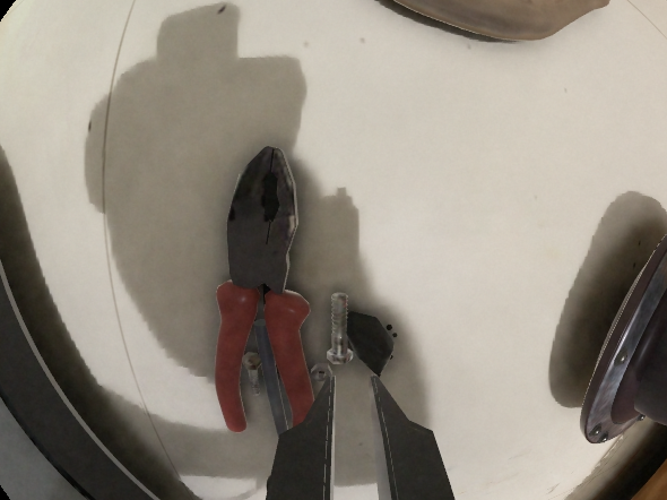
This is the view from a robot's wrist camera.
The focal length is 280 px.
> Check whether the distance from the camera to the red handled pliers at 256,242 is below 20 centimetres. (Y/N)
Y
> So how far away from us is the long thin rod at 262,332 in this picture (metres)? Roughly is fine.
approximately 0.14 metres
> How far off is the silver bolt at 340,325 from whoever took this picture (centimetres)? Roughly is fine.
approximately 14 centimetres
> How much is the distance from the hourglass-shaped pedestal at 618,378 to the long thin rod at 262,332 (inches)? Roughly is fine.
approximately 9 inches
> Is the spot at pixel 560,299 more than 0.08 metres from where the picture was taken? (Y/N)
Y
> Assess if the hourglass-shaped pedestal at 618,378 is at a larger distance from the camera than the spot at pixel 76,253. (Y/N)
N
